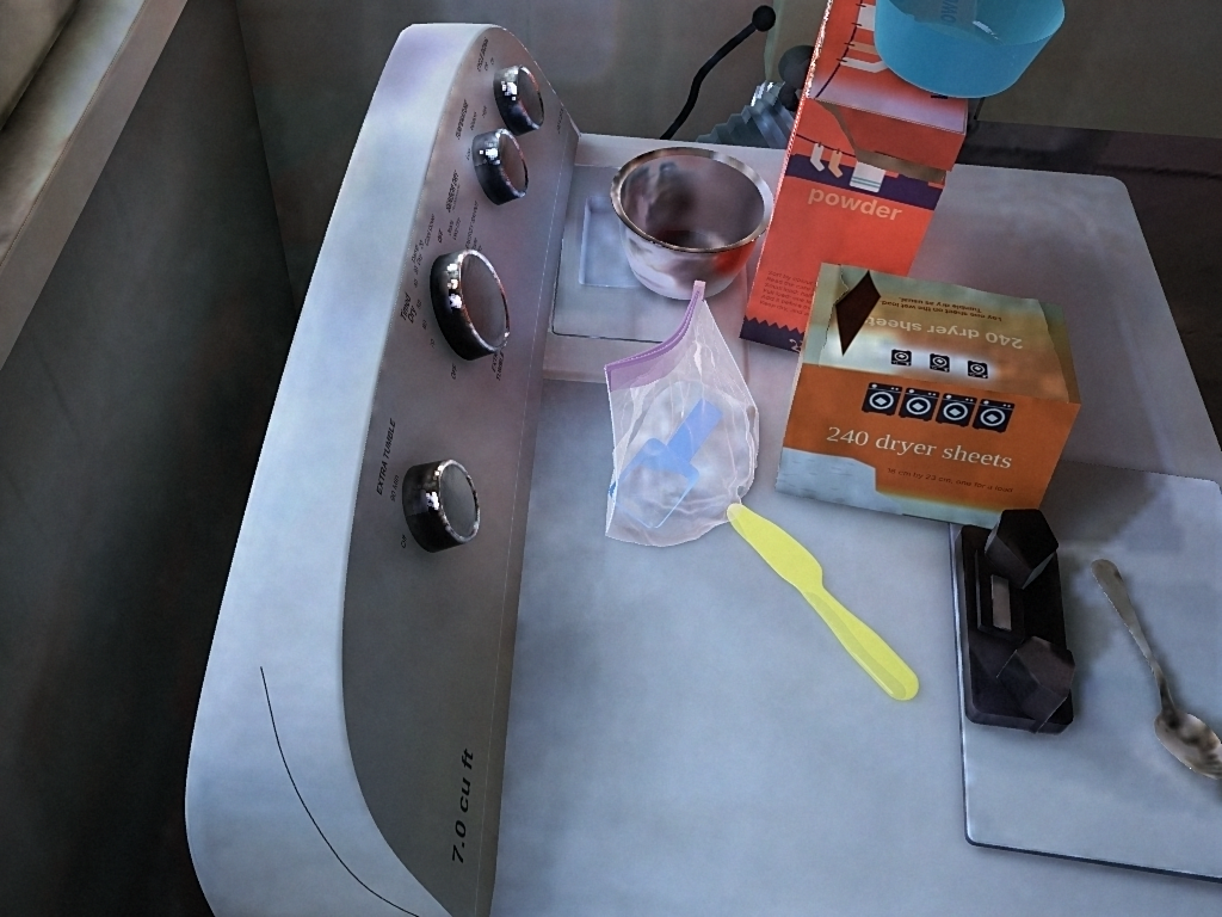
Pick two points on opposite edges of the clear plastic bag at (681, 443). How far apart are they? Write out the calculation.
Physical size ≈ 14.6 cm
Edges: (680, 323), (682, 543)
Size in the image = √((682 − 680)² + (543 − 323)²) = 220 px
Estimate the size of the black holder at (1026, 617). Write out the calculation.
Physical size ≈ 14.0 cm
Edges: (1008, 509), (1023, 729)
Size in the image = √((1023 − 1008)² + (729 − 509)²) = 221 px
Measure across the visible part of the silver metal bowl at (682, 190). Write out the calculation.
Physical size ≈ 12.4 cm
Edges: (678, 146), (716, 293)
Size in the image = √((716 − 678)² + (293 − 146)²) = 152 px
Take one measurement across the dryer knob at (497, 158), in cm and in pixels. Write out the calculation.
Physical size ≈ 5.0 cm
Edges: (488, 131), (511, 200)
Size in the image = √((511 − 488)² + (200 − 131)²) = 73 px
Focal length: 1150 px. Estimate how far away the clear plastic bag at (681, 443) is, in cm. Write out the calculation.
Distance from the camera = focal length × physical size ÷ size in the image = 1150 × 14.6 ÷ 220 = 76.3 cm
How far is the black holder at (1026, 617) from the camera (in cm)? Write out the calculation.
Distance from the camera = focal length × physical size ÷ size in the image = 1150 × 14.0 ÷ 221 = 72.9 cm
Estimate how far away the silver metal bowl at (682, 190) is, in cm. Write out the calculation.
Distance from the camera = focal length × physical size ÷ size in the image = 1150 × 12.4 ÷ 152 = 93.8 cm
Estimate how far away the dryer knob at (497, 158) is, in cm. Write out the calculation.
Distance from the camera = focal length × physical size ÷ size in the image = 1150 × 5.0 ÷ 73 = 78.8 cm
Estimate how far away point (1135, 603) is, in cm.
75.7
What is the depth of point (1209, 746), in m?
0.682
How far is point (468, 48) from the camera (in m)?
0.842
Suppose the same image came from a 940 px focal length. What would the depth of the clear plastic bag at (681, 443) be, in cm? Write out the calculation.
Distance from the camera = focal length × physical size ÷ size in the image = 940 × 14.6 ÷ 220 = 62.4 cm
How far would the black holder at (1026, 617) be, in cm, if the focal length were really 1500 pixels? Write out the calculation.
Distance from the camera = focal length × physical size ÷ size in the image = 1500 × 14.0 ÷ 221 = 95.0 cm
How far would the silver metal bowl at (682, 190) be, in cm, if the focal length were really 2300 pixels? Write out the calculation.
Distance from the camera = focal length × physical size ÷ size in the image = 2300 × 12.4 ÷ 152 = 187.6 cm
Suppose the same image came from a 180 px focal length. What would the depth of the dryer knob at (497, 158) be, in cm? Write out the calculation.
Distance from the camera = focal length × physical size ÷ size in the image = 180 × 5.0 ÷ 73 = 12.3 cm
